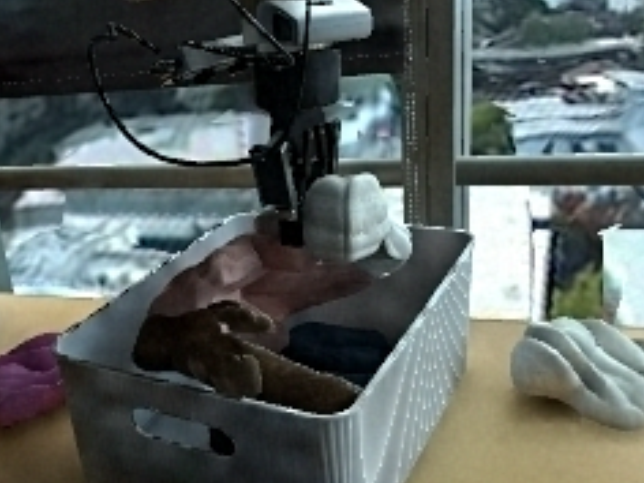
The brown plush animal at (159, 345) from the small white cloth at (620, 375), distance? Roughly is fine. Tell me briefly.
roughly 0.48 metres
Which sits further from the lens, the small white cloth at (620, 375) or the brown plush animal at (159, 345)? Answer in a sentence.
The small white cloth lies farther out.
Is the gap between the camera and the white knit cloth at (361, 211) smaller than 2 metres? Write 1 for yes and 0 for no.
1
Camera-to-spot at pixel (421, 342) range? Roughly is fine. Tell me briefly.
0.75 metres.
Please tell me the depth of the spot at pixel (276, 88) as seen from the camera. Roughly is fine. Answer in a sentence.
I'd say 0.69 metres.
